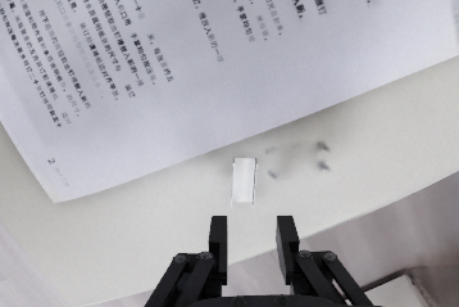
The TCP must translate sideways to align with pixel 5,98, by 5.1 inches to the left.
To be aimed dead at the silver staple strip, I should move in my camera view up.
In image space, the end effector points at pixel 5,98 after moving up.
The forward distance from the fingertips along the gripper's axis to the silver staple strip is 1.4 inches.
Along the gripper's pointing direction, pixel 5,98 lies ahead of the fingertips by 1.1 inches.
